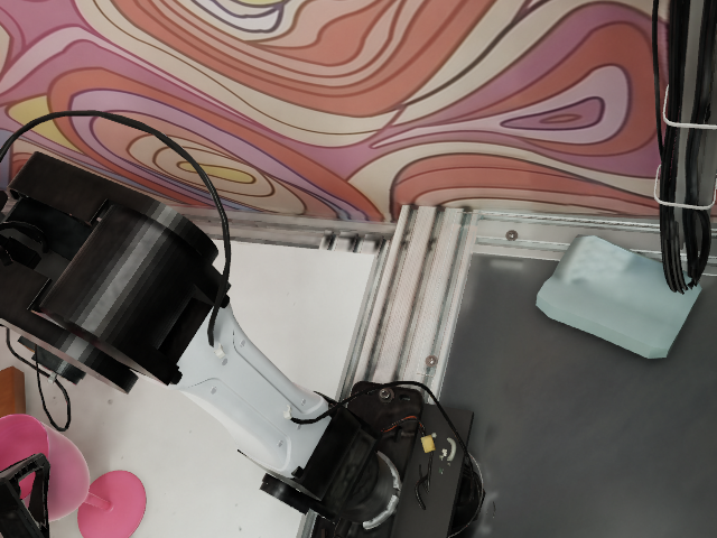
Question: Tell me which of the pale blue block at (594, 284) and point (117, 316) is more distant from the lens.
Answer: the pale blue block at (594, 284)

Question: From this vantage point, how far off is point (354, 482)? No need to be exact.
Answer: roughly 65 centimeters

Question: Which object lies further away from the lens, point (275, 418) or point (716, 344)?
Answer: point (716, 344)

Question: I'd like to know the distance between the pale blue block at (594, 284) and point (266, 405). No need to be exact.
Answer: roughly 37 centimeters

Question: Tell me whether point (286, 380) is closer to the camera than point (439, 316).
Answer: yes

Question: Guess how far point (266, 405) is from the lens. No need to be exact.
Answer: roughly 53 centimeters

